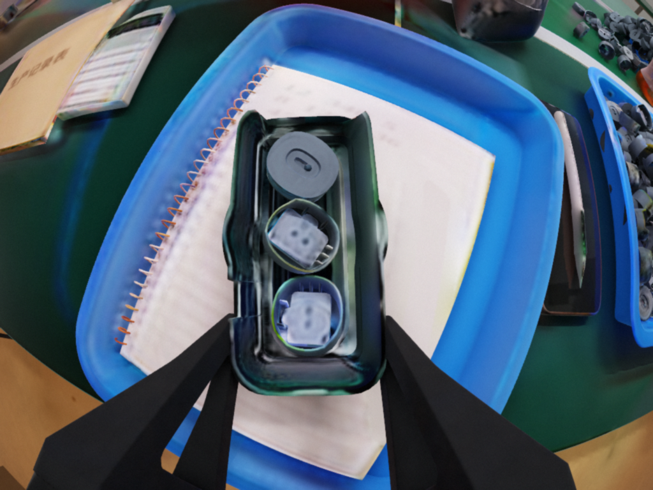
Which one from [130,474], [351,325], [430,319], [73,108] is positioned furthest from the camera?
[73,108]

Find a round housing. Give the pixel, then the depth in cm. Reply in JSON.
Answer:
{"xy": [315, 308], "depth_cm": 10.3}

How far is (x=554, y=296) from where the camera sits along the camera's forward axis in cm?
13.0

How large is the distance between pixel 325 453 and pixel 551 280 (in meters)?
0.162

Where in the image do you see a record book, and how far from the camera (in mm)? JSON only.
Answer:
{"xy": [38, 121], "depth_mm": 151}

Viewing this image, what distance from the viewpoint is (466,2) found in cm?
15.8

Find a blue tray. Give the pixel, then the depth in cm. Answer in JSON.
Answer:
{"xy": [601, 115], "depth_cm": 15.0}

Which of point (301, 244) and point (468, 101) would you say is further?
point (468, 101)

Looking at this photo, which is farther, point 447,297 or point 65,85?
point 65,85

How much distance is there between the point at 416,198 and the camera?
13.8 cm

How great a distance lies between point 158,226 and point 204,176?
0.128ft

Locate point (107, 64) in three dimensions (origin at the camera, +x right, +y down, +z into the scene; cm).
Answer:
(-19.5, -16.0, 15.9)

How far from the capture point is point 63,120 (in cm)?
16.2

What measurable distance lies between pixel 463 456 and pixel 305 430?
107mm

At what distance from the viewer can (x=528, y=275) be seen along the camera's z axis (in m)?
0.120

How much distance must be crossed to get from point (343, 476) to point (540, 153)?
0.227 meters

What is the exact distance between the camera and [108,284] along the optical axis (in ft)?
0.387

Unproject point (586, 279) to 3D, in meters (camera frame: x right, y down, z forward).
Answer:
(0.176, 0.023, 0.132)

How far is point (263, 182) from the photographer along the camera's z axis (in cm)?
11.5

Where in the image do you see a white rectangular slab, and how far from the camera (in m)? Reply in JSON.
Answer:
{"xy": [115, 67], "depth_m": 0.158}

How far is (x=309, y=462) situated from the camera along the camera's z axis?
0.375 feet
